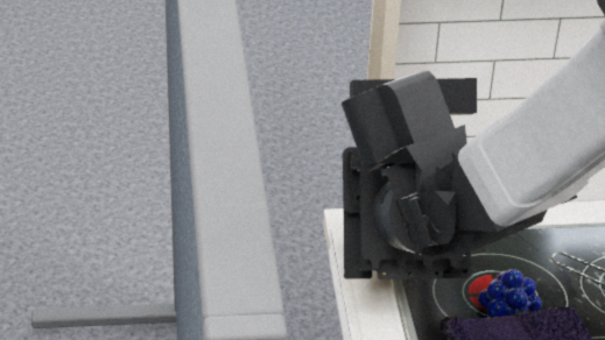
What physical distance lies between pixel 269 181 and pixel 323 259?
0.23 meters

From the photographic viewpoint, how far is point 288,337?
6.575 feet

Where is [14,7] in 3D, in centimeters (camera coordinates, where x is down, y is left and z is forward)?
(-34.8, 61.6, 284.0)

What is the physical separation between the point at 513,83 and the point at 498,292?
0.18 meters

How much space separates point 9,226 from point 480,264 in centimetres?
125.2

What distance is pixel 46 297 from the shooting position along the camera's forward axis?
2.06 meters

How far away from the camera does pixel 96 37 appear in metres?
2.74

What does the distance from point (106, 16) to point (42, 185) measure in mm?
621

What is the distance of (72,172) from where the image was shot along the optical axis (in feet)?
7.68

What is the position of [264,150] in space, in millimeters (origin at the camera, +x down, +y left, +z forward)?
(-35, 70, 2416)

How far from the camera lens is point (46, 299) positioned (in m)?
2.05

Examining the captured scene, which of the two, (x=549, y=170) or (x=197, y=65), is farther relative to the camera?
(x=197, y=65)

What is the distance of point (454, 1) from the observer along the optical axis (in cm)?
108.5

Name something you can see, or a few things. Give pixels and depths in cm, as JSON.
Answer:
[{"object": "blue grape bunch toy", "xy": [503, 297], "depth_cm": 106.7}]

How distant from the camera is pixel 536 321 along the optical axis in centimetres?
104.5

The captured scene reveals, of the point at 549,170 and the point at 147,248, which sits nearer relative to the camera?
the point at 549,170

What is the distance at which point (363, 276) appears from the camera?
1031 mm
